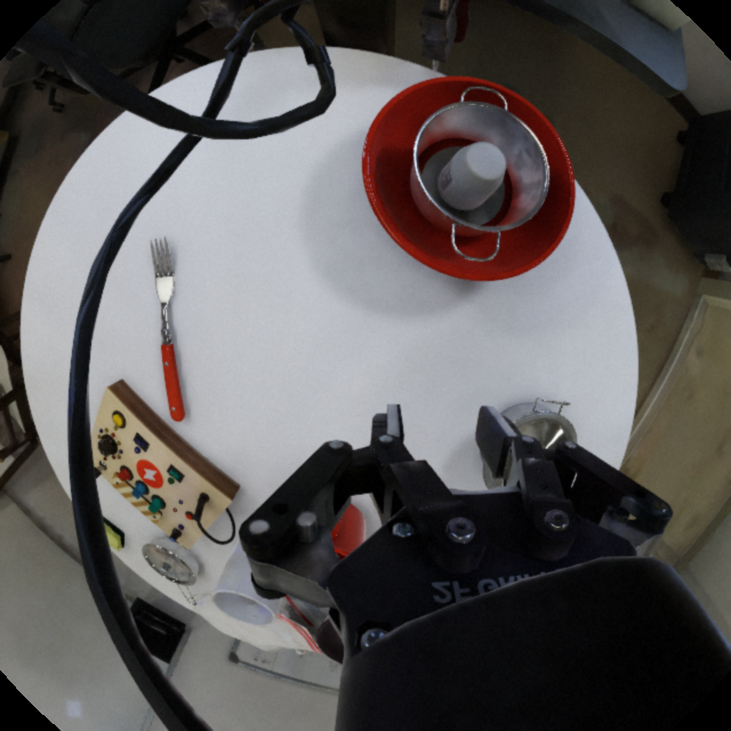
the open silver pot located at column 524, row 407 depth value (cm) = 28.3
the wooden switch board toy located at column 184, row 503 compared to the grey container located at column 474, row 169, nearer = grey container
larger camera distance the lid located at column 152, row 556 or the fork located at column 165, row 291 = lid
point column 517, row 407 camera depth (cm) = 28.7
